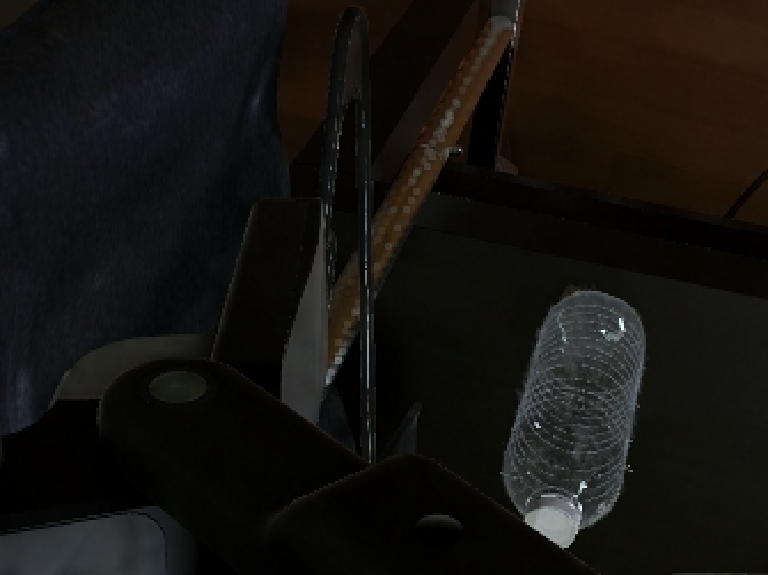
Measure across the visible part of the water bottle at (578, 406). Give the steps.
True size: about 7.1 cm
Edges: (515, 392), (639, 421)
Apparent size = sqrt((639 - 515)^2 + (421 - 392)^2) = 127 px
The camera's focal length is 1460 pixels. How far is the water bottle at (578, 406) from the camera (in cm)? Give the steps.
Depth = focal length * true size / apparent size = 1460 * 7.1 / 127 = 81.6 cm
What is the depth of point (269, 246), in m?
0.14
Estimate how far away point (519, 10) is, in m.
1.20
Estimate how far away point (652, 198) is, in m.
1.38
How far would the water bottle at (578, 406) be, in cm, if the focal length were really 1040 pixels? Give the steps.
Depth = focal length * true size / apparent size = 1040 * 7.1 / 127 = 58.1 cm
